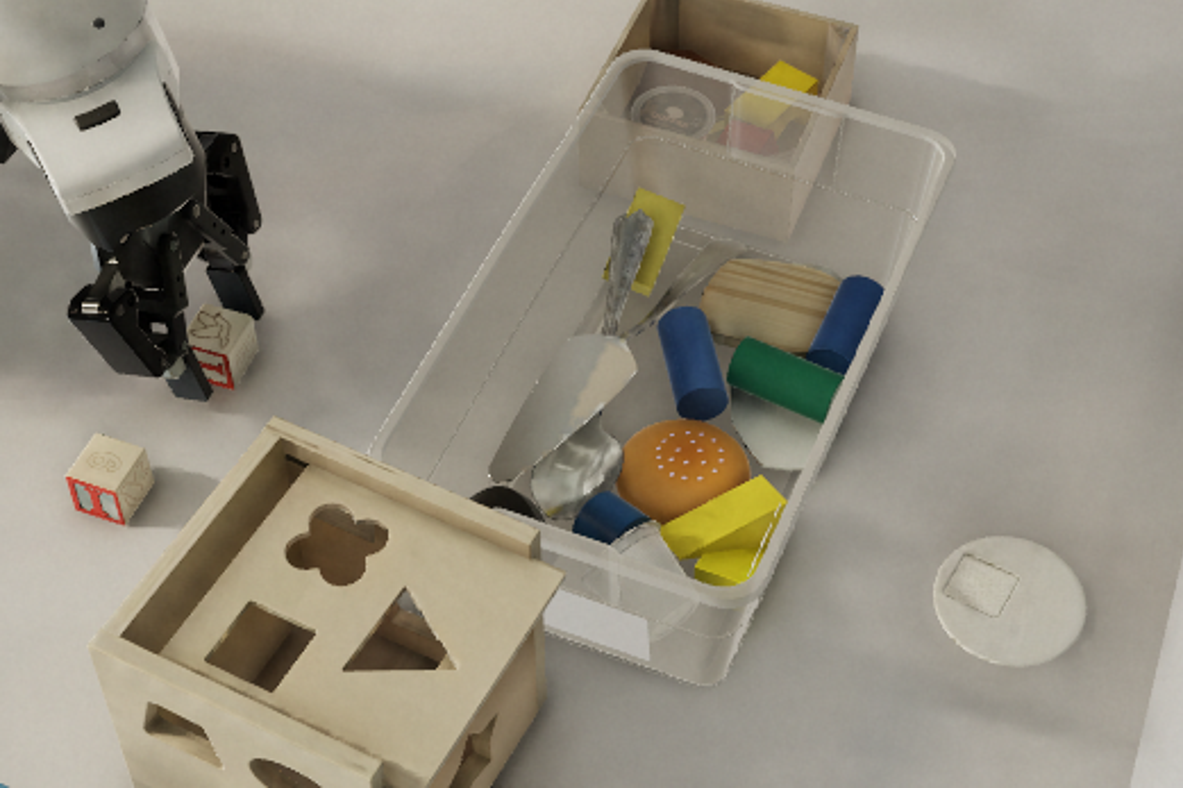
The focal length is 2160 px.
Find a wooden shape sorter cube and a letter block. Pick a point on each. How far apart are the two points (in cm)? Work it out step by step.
Wooden shape sorter cube: at (250, 630), depth ≈ 103.0 cm
Letter block: at (112, 475), depth ≈ 110.3 cm
Difference across the image ≈ 11.1 cm
Depth difference = 110.3 - 103.0 = 7.3 cm
Distance = sqrt(difference across the image^2 + depth difference^2) = sqrt(11.1^2 + 7.3^2) = 13.3 cm
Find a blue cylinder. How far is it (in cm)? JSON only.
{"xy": [689, 378], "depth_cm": 116.2}
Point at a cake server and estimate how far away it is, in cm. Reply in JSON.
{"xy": [589, 364], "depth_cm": 116.8}
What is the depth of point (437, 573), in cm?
95.3
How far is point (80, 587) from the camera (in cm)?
109.4
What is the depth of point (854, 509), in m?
1.146
